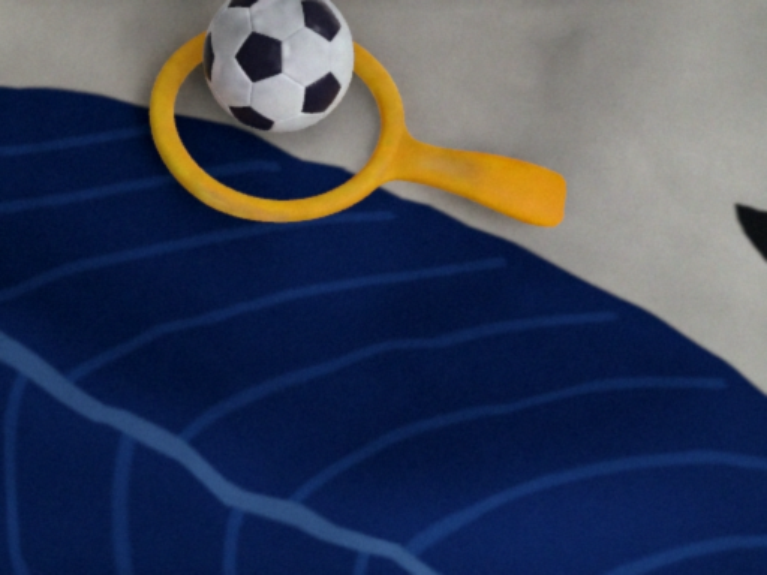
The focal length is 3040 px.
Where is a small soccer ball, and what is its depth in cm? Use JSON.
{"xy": [256, 71], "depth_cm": 70.7}
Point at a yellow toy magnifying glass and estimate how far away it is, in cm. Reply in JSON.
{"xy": [541, 192], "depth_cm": 72.2}
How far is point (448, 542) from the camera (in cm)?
65.9
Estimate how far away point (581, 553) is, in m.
0.661
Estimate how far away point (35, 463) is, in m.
0.675
